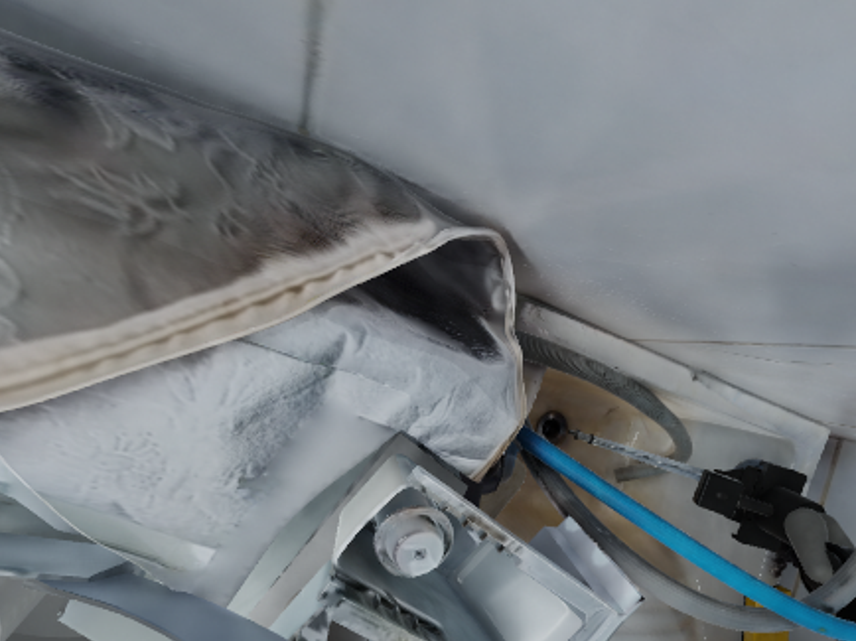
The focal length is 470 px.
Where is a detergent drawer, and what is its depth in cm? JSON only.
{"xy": [517, 610], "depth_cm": 25.2}
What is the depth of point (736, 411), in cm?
61.9
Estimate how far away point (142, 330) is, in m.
0.173
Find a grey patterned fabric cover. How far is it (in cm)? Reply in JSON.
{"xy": [174, 284], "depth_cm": 17.8}
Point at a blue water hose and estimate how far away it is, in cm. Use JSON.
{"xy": [756, 592], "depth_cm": 29.8}
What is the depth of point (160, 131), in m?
0.204
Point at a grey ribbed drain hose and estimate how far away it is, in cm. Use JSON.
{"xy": [553, 357], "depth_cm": 46.2}
